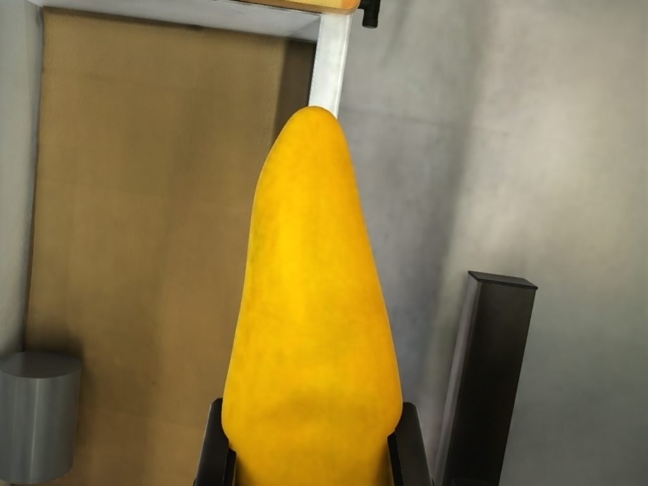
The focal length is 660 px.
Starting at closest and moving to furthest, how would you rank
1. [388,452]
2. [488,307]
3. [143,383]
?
[388,452] → [143,383] → [488,307]

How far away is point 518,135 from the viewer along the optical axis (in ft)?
2.736

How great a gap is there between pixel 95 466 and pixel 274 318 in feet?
1.045

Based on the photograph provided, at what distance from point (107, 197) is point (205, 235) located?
5.9cm

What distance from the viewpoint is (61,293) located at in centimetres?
37.7

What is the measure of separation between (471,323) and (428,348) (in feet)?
0.279

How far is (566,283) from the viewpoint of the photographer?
862 millimetres

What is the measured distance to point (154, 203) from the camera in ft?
1.182

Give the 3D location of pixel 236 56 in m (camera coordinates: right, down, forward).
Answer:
(-0.046, -0.098, 0.345)

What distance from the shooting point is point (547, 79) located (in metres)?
0.824

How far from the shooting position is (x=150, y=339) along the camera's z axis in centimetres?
37.4

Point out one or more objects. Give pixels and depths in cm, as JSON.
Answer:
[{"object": "orange-yellow carrot", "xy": [299, 366], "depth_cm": 12.2}]

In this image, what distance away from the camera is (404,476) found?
0.115m

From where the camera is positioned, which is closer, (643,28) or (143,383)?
(143,383)

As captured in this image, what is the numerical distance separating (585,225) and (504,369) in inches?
8.45

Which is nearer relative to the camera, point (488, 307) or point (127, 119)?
point (127, 119)

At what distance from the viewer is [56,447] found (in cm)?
35.7

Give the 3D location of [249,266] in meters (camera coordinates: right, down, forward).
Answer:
(-0.015, 0.005, 0.130)
